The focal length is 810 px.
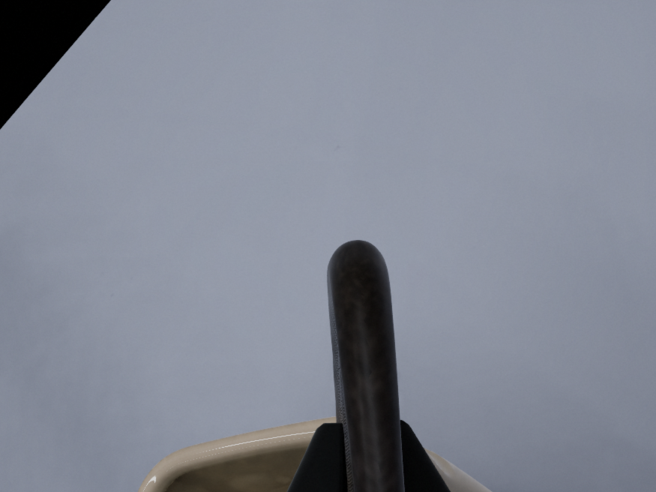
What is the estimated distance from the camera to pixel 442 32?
0.389 metres

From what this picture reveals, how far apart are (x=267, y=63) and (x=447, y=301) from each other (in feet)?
0.621

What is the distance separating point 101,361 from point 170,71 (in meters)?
0.180

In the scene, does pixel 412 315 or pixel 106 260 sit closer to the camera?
pixel 412 315

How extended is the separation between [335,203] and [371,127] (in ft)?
0.136

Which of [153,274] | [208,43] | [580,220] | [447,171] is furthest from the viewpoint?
[208,43]

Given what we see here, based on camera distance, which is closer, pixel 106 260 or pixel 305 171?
pixel 305 171

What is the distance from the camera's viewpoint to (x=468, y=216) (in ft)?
1.102

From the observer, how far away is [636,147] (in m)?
0.312

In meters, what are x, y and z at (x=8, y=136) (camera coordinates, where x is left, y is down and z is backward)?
(0.210, -0.072, -0.532)

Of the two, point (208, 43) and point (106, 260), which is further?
point (208, 43)

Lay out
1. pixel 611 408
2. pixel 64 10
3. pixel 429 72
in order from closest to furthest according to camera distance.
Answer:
pixel 611 408, pixel 429 72, pixel 64 10

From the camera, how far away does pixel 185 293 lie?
396mm

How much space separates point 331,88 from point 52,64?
3.457 feet

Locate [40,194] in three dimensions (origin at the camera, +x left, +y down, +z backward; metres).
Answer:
(0.173, -0.031, -0.488)

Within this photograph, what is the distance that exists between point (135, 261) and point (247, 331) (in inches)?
3.61

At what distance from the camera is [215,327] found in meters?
0.377

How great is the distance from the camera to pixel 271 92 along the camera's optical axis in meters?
0.431

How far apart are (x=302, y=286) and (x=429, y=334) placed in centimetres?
6.9

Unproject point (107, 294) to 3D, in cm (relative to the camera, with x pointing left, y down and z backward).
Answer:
(11.5, 2.5, -42.3)

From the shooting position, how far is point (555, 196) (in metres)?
0.320

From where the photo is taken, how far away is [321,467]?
92mm

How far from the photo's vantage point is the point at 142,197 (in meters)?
0.444
